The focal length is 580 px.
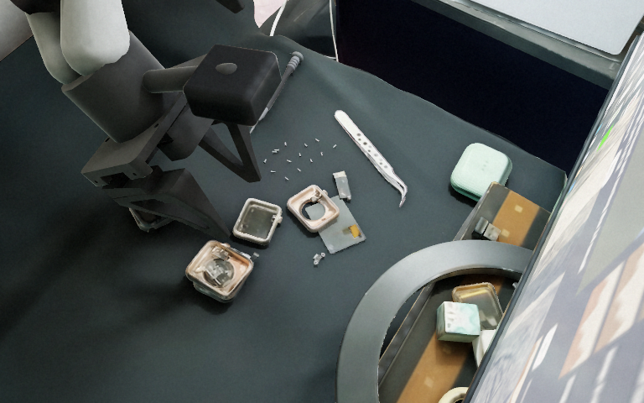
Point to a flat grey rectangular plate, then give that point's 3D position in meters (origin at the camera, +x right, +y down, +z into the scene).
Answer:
(333, 238), at (0.010, 0.032, 0.491)

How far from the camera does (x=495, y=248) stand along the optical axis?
41.4 centimetres

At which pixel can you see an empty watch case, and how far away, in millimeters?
(251,218), 496 millimeters

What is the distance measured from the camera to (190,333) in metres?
0.441

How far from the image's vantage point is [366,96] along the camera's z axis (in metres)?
0.587

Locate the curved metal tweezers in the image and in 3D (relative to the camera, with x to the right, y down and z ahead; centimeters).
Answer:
(379, 160), at (5.3, -3.7, 53.3)

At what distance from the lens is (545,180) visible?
0.542m

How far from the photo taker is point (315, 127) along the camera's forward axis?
560 millimetres

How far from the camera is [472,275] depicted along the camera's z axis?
41.1 cm

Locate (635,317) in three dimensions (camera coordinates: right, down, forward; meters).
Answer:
(0.067, 0.025, 0.124)

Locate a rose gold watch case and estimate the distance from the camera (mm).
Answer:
[210,269], 458 mm

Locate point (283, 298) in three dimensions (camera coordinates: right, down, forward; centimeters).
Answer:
(-3.1, 7.7, 46.1)

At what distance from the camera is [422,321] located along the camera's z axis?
0.391 metres

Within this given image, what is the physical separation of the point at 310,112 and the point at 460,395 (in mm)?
310

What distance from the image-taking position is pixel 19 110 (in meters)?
0.585

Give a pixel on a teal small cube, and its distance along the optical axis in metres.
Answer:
[468,328], 0.369 metres

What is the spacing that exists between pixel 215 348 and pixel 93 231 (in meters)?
0.150

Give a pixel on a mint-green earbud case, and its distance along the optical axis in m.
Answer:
(491, 164), 0.520 m

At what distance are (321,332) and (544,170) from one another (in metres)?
0.266

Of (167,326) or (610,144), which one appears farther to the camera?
(167,326)

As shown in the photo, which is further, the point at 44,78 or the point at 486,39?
the point at 44,78

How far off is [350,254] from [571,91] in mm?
261

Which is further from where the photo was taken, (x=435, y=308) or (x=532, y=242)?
(x=532, y=242)
